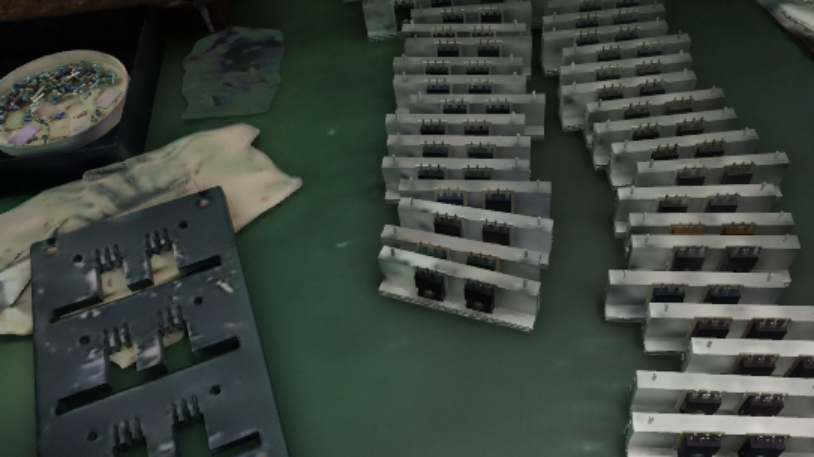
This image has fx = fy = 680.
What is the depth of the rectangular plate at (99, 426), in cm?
34.7
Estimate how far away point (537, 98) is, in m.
0.459
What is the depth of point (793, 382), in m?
0.331
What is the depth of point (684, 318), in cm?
35.5
